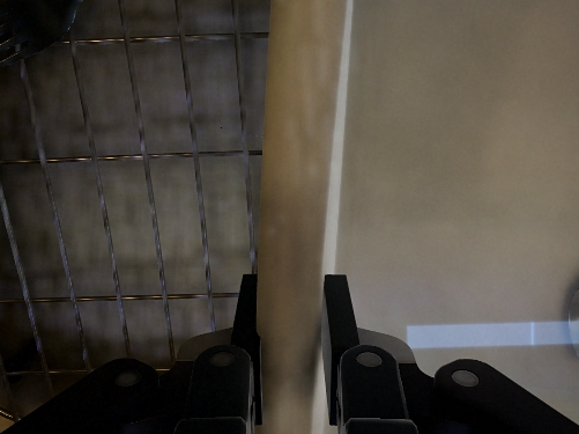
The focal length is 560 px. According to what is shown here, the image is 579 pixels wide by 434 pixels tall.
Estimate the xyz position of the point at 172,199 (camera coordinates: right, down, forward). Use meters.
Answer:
(-0.071, -0.011, 0.340)

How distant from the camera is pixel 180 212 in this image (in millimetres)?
343

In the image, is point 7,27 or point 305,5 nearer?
point 305,5

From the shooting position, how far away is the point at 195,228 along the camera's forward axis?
0.348m

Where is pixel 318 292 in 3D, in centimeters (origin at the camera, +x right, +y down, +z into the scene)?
(0.6, 1.7, 12.3)

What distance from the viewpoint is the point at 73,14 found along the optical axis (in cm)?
26.1

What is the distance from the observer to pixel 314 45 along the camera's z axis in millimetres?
100

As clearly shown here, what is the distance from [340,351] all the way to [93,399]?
0.170 feet

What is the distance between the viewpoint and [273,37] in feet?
0.336

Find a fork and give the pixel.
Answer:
(30,16)

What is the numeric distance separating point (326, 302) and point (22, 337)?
0.296m

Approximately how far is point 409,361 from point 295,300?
0.030m

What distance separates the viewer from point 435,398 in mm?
113

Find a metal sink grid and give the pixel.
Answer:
(10, 367)

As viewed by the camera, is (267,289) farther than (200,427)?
Yes

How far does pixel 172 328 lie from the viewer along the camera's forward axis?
1.211 feet

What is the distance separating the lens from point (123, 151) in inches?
12.83

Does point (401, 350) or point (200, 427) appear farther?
point (401, 350)

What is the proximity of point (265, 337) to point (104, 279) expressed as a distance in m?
0.256
